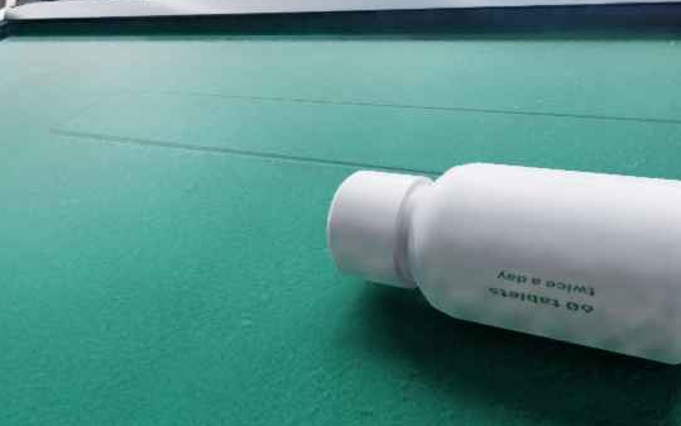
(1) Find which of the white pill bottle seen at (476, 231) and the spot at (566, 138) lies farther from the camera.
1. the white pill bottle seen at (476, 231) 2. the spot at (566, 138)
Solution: 2
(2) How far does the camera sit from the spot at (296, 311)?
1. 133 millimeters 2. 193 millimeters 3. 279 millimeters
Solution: 2
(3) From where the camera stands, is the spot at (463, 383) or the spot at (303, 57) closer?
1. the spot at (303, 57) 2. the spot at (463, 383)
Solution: 2
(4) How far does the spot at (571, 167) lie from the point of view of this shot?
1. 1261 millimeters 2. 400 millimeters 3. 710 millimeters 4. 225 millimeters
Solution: 4
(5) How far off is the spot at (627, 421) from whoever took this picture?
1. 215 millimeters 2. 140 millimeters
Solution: 2
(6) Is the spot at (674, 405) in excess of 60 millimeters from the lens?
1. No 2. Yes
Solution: 2
